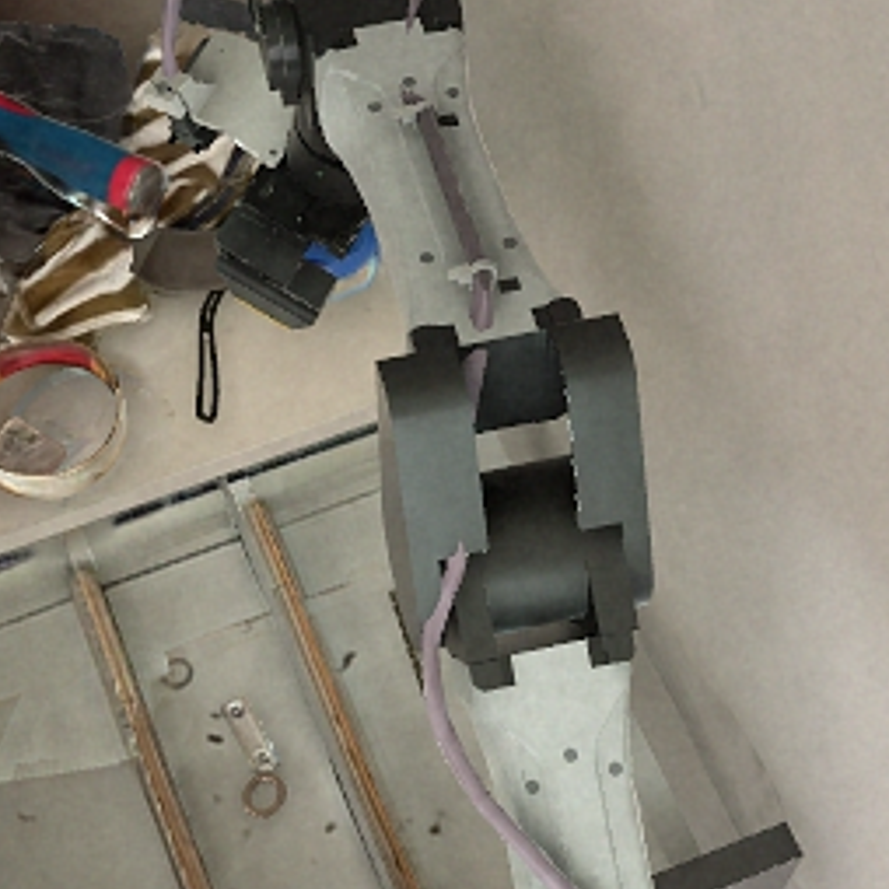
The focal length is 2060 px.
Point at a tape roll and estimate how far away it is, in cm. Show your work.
Position in the image: (85, 358)
Edge pixels: (43, 336), (43, 499)
Apparent size = 499 - 336 = 163 px
True size ≈ 9.1 cm
Depth = focal length * true size / apparent size = 2060 * 9.1 / 163 = 115.0 cm
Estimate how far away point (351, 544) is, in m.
1.284
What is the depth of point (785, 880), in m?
1.017
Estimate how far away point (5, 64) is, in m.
1.186
